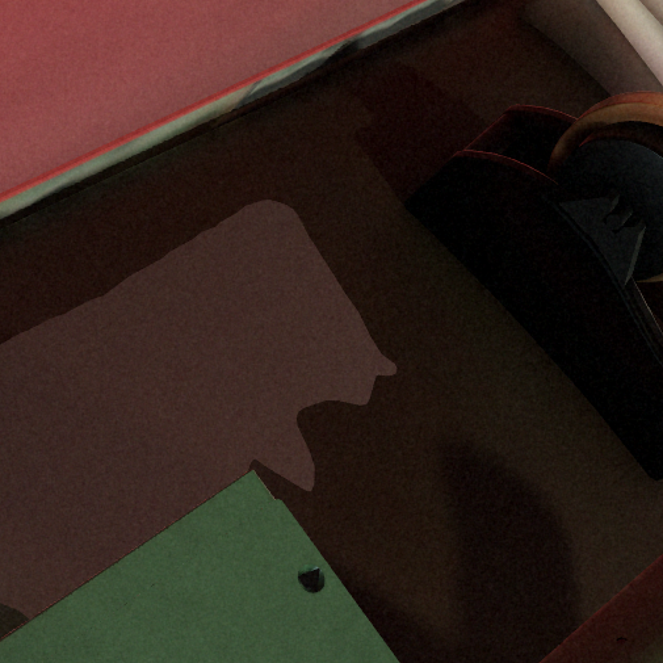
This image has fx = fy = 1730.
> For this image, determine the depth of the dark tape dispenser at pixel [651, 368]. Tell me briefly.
Depth: 84.6 cm.
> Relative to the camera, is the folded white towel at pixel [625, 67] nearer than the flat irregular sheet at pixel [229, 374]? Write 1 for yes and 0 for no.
0
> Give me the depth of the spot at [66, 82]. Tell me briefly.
63.7 cm.
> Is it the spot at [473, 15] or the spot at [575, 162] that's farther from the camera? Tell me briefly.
The spot at [473, 15] is the farther one.
